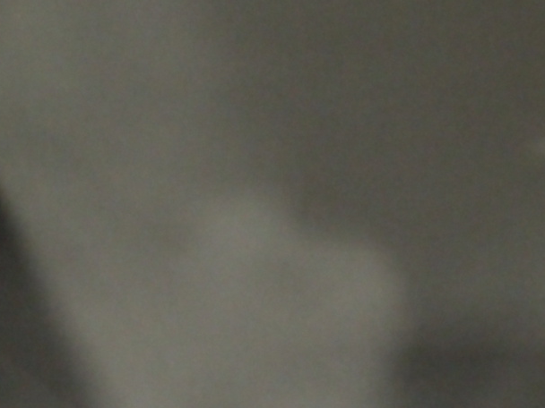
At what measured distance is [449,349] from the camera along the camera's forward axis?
0.084 m

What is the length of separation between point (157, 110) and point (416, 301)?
0.027 metres

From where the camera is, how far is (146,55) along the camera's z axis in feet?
0.220

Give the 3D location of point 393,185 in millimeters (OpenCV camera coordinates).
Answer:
(9, -1, 74)

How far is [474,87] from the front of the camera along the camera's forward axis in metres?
0.069

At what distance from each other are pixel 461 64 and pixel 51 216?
3.1 centimetres

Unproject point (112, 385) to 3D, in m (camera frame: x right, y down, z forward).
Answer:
(-0.014, 0.016, 0.085)

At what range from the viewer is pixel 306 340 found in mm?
83

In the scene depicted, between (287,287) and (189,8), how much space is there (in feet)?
0.081

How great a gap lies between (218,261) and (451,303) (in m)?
0.019

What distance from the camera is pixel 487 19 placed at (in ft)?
0.218

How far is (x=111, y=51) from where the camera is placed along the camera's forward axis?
6.7 centimetres

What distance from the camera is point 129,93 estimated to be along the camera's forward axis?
0.225ft

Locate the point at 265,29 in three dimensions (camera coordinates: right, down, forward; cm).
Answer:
(0.0, -1.1, 6.6)

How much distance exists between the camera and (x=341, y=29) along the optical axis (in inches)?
2.61

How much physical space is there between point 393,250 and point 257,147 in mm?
14

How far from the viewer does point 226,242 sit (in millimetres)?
77
